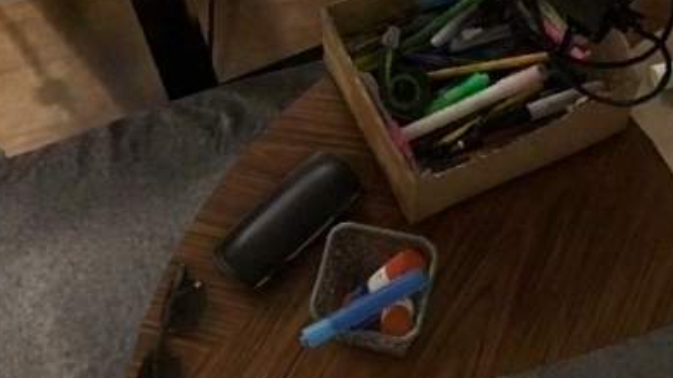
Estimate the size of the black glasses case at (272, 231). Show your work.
Actual size ≈ 16.0 cm
Endpoints: (226, 274), (348, 163)
Size in the image = √((348 - 226)² + (274 - 163)²) = 165 px
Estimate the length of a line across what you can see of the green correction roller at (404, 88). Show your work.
Actual size ≈ 5.7 cm
Endpoints: (404, 57), (404, 116)
Size in the image = 116 - 57 = 59 px
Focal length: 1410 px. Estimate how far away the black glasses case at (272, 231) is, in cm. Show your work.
Distance from the camera = focal length × actual size / size in the image = 1410 × 16.0 / 165 = 136.7 cm
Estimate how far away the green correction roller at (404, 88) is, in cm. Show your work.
Distance from the camera = focal length × actual size / size in the image = 1410 × 5.7 / 59 = 136.2 cm
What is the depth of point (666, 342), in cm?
176.1
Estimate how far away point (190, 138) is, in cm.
196.4
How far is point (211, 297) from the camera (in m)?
1.366
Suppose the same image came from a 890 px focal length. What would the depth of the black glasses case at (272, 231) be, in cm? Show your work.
Distance from the camera = focal length × actual size / size in the image = 890 × 16.0 / 165 = 86.3 cm
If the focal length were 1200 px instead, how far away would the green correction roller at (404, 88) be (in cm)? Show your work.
Distance from the camera = focal length × actual size / size in the image = 1200 × 5.7 / 59 = 115.9 cm
